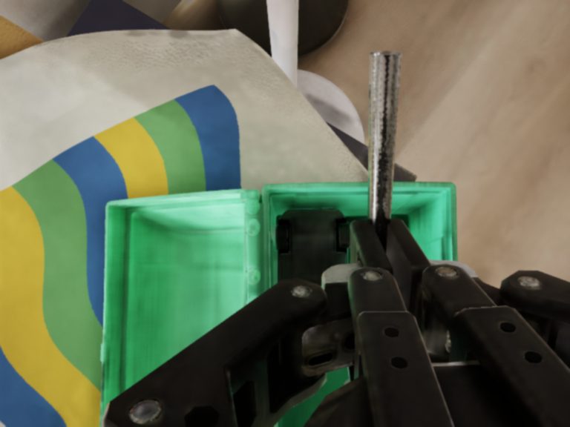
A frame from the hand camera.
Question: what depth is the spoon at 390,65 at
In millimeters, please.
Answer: 143 mm

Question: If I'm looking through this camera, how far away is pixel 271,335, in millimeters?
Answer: 107 mm

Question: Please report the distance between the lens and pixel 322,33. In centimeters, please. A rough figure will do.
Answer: 122 cm

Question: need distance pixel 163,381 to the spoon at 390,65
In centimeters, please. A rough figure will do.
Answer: 10 cm

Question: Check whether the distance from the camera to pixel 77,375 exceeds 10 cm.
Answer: yes

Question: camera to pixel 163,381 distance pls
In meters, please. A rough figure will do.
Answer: 0.09 m

